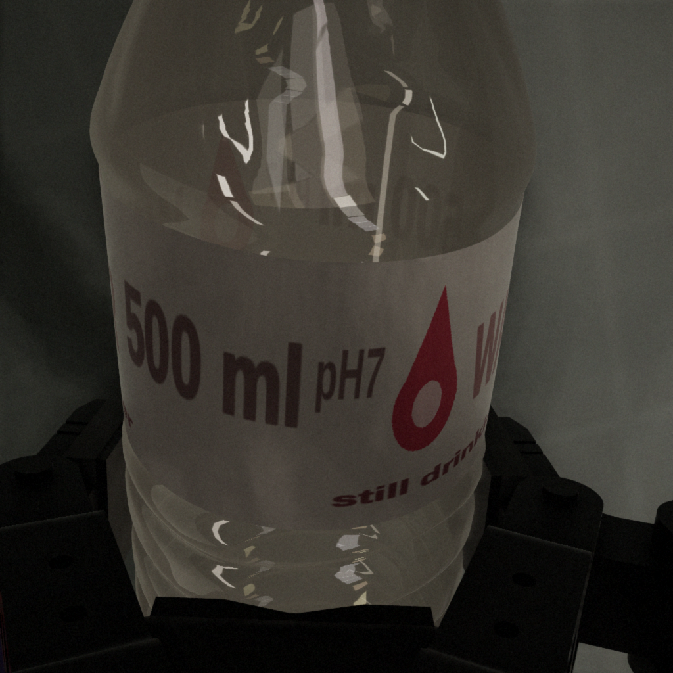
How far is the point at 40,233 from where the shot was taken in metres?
0.147

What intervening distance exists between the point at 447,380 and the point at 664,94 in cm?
7.0

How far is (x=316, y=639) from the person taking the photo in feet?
0.275

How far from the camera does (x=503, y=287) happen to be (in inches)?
4.12

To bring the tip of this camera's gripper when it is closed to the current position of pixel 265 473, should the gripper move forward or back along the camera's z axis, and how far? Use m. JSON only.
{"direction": "back", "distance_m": 0.054}

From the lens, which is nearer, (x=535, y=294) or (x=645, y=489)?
(x=535, y=294)

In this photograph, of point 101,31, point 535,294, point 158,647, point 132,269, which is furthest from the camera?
point 535,294

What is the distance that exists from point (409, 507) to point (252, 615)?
0.098 ft

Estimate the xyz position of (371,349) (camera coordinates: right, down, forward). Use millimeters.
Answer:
(4, 2, 91)

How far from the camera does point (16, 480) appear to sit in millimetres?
110

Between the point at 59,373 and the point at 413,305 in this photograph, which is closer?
the point at 413,305

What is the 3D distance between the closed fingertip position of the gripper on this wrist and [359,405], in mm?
62

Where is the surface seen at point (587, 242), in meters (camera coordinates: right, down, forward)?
(0.046, -0.017, 0.149)

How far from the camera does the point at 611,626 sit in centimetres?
11.1

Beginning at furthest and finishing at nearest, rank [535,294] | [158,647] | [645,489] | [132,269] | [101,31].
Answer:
[645,489] > [535,294] > [101,31] > [132,269] > [158,647]

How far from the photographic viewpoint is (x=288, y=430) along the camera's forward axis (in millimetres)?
97

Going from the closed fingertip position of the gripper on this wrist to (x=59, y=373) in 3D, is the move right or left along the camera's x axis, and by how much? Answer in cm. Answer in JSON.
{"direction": "left", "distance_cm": 5.0}

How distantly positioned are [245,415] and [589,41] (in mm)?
83

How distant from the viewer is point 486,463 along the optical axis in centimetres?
12.4

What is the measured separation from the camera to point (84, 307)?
0.156 m

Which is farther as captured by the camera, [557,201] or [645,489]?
[645,489]

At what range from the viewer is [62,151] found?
0.139 m

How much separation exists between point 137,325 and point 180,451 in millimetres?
17

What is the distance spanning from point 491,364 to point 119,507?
62 millimetres

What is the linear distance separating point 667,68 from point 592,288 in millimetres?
42

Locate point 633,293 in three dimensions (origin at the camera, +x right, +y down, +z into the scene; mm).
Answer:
(57, -8, 155)

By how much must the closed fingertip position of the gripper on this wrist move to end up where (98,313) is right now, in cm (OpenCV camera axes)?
(-4.0, -2.3, 0.1)
